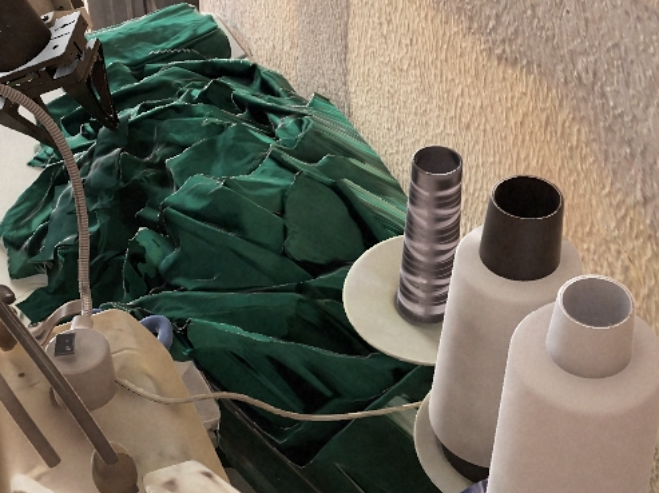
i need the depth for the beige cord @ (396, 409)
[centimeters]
76.3

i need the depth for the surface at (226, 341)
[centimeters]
79.8

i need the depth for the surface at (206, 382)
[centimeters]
77.0

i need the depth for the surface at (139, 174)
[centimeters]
96.4

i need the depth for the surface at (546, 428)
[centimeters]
45.7

